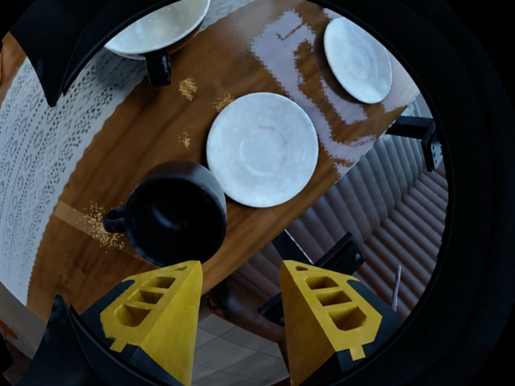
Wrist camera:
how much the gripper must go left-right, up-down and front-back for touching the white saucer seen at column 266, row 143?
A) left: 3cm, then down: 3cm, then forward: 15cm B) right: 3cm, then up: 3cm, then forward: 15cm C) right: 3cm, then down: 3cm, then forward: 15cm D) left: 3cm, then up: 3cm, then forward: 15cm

B) right: 3cm, then up: 3cm, then forward: 15cm

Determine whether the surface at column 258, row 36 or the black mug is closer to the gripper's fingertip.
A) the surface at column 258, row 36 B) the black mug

B) the black mug

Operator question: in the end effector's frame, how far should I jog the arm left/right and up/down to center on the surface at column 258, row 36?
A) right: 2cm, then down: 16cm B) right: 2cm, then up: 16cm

B) right: 2cm, then up: 16cm

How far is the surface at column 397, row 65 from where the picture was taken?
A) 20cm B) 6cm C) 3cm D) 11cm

A) 20cm

